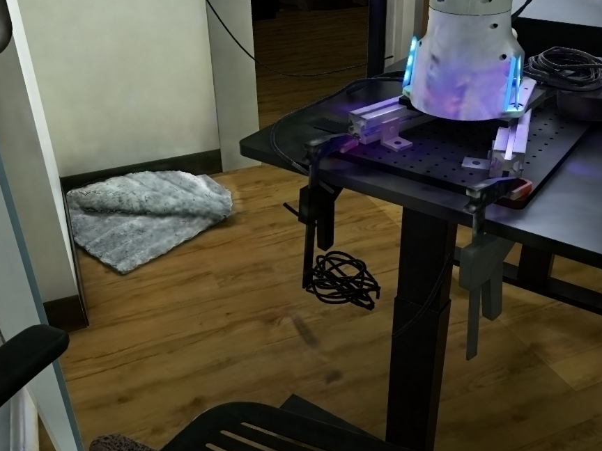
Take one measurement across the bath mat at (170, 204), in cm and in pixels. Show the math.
Real size ≈ 58.9 cm
Edges: (73, 238), (224, 186)
Size in pixels = √((224 - 73)² + (238 - 186)²) = 160 px
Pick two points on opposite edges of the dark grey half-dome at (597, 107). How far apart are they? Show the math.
Real size ≈ 4.7 cm
Edges: (596, 91), (599, 121)
Size in pixels = √((599 - 596)² + (121 - 91)²) = 30 px
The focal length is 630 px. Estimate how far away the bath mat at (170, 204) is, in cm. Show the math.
Distance = focal length × real size / size in pixels = 630 × 58.9 / 160 = 231.9 cm
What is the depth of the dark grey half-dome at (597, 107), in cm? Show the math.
Distance = focal length × real size / size in pixels = 630 × 4.7 / 30 = 98.7 cm
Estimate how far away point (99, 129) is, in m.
2.347
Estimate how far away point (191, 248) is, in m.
2.113
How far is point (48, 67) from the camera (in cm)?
218.4
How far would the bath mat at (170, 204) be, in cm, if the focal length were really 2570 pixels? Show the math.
Distance = focal length × real size / size in pixels = 2570 × 58.9 / 160 = 946.1 cm
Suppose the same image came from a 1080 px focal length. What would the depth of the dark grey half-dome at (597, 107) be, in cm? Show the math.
Distance = focal length × real size / size in pixels = 1080 × 4.7 / 30 = 169.2 cm
